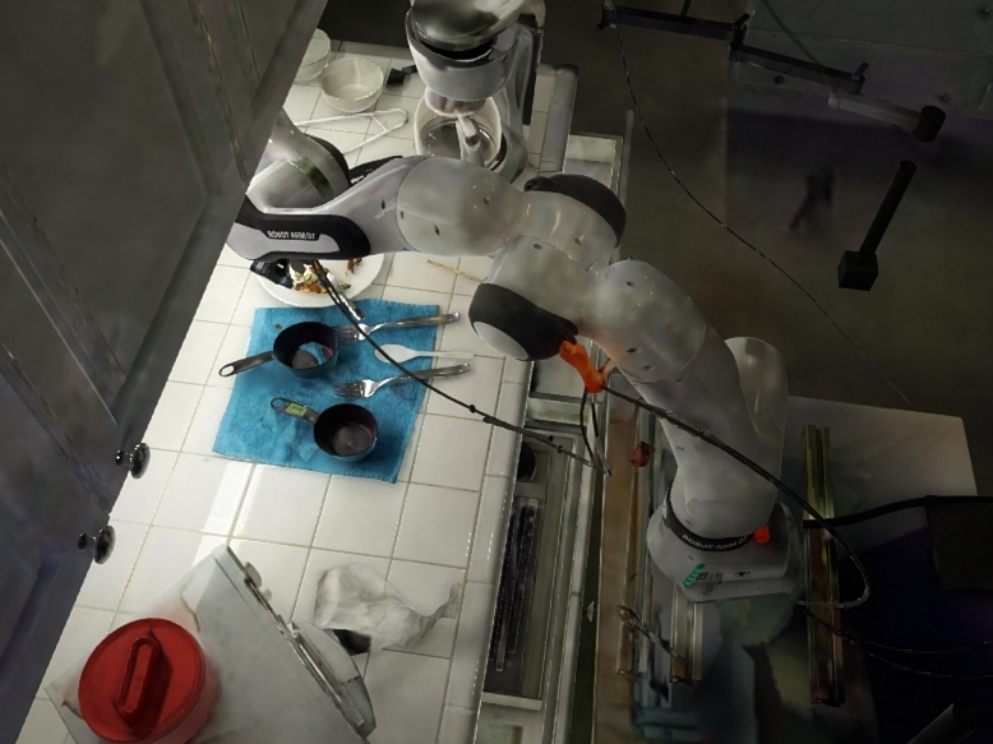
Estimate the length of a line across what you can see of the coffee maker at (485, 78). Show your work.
True size ~ 20.2 cm
Endpoints: (418, 70), (535, 84)
Size in the image = sqrt((535 - 418)**2 + (84 - 70)**2) = 118 px
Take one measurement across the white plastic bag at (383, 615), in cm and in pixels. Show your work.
True size ~ 16.1 cm
Endpoints: (315, 603), (433, 624)
Size in the image = sqrt((433 - 315)**2 + (624 - 603)**2) = 120 px
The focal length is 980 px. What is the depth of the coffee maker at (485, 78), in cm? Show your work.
Depth = focal length * true size / size in the image = 980 * 20.2 / 118 = 167.8 cm
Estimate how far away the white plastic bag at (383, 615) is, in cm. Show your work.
Depth = focal length * true size / size in the image = 980 * 16.1 / 120 = 131.5 cm
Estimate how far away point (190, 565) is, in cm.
130.4
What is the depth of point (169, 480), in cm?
137.7
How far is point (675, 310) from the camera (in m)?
1.013
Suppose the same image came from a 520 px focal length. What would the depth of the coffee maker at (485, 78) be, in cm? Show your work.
Depth = focal length * true size / size in the image = 520 * 20.2 / 118 = 89.0 cm
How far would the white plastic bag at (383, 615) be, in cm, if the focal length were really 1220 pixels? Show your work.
Depth = focal length * true size / size in the image = 1220 * 16.1 / 120 = 163.7 cm
